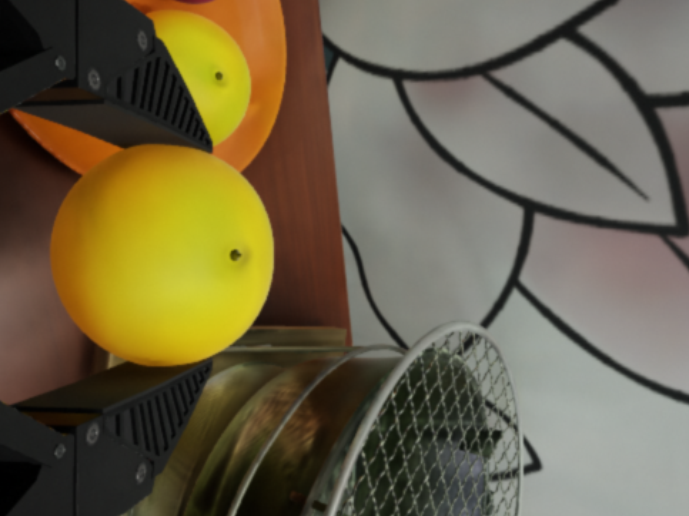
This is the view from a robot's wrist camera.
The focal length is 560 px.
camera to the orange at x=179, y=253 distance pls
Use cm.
16.2 cm
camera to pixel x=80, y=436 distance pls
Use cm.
12.6 cm
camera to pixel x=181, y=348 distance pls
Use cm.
17.4 cm
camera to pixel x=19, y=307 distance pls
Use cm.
28.3 cm
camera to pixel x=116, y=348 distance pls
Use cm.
17.2 cm
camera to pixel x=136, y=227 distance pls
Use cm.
15.9 cm
